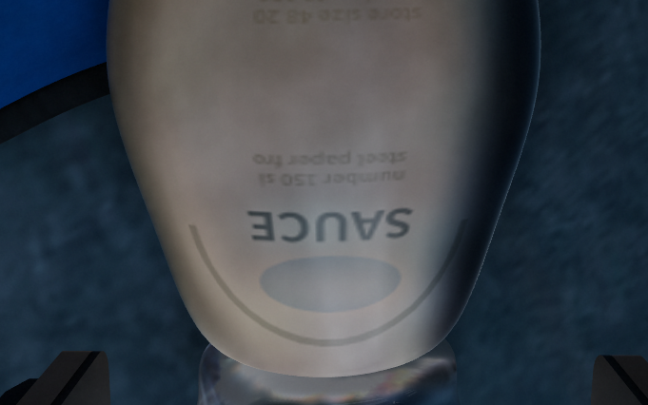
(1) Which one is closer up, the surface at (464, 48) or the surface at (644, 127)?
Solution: The surface at (464, 48)
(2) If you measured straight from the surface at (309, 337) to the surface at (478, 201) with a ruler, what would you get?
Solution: 0.047 metres
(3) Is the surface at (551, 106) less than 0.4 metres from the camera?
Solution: Yes
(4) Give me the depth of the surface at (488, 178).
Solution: 0.173 metres
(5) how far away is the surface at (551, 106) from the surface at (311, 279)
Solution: 0.080 metres
